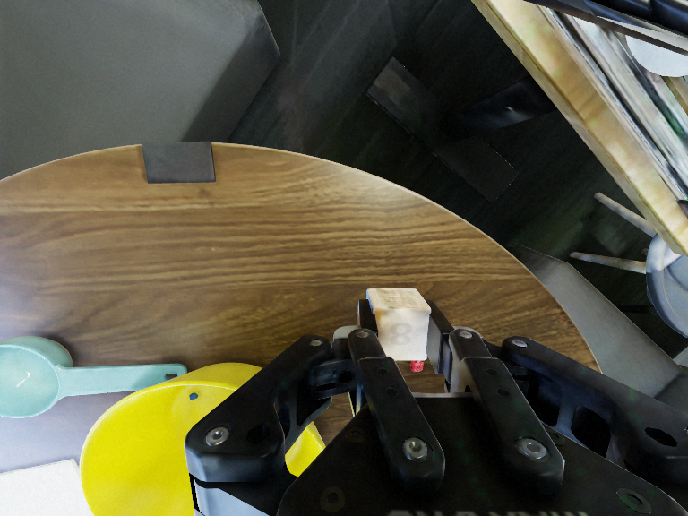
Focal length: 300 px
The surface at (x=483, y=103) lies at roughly 724 mm from the camera.
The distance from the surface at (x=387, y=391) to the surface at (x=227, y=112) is 1104 mm.
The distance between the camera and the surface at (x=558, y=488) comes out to 62 mm.
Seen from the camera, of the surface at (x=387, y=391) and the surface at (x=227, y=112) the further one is the surface at (x=227, y=112).
